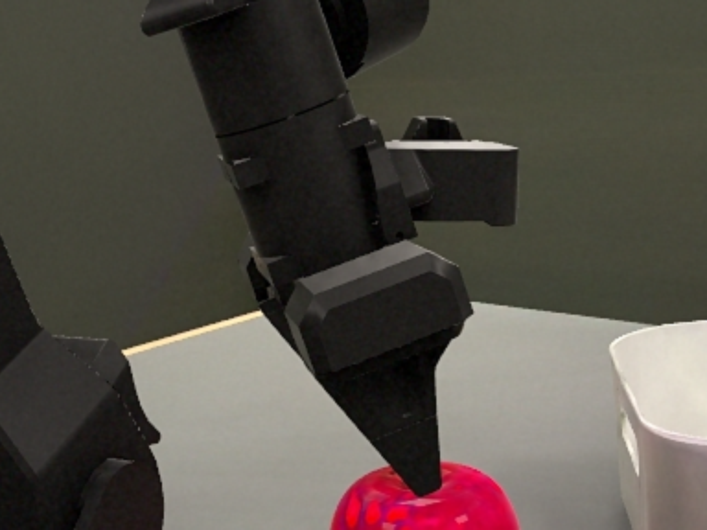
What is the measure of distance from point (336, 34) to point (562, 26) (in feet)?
4.590

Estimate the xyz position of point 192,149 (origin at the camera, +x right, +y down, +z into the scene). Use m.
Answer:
(-0.247, -0.176, 2.362)

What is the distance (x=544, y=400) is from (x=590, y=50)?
1.051m

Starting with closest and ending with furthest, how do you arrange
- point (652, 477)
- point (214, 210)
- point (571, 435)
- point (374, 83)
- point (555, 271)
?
point (652, 477) < point (571, 435) < point (555, 271) < point (374, 83) < point (214, 210)

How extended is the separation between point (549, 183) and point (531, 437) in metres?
1.157

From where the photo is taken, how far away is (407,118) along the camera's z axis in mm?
2199

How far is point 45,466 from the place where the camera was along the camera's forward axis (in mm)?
455

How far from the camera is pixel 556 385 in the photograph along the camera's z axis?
103.0cm

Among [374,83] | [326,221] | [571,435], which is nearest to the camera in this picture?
[326,221]

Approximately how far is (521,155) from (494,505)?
146.7cm

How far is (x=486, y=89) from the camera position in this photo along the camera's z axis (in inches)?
82.37

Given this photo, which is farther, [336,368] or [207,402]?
[207,402]

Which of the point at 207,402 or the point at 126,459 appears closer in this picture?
the point at 126,459

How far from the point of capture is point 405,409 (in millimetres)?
588

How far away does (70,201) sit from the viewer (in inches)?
86.65

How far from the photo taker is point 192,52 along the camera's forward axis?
598mm

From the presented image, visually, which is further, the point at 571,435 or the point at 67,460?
the point at 571,435

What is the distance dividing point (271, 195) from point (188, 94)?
1777 mm

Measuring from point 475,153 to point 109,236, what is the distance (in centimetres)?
169.5

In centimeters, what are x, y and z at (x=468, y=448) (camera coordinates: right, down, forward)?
(6.8, 10.9, 91.2)

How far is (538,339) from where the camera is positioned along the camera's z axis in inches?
45.48

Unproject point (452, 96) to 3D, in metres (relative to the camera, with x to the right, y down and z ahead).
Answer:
(0.137, -0.234, 2.136)

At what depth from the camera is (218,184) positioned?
2406 millimetres
